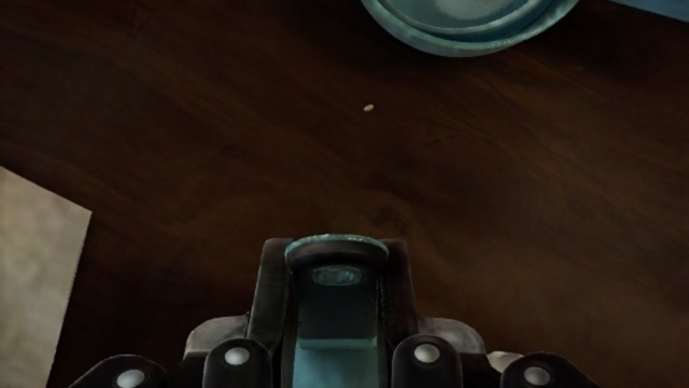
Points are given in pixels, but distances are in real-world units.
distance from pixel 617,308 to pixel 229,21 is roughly 19.3 cm
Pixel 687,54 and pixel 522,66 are 6.7 cm apart.
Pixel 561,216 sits 32.4 cm from the camera.
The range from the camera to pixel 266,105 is 32.7 cm.
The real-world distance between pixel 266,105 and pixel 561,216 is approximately 12.6 cm.
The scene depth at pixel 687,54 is 33.0 cm.
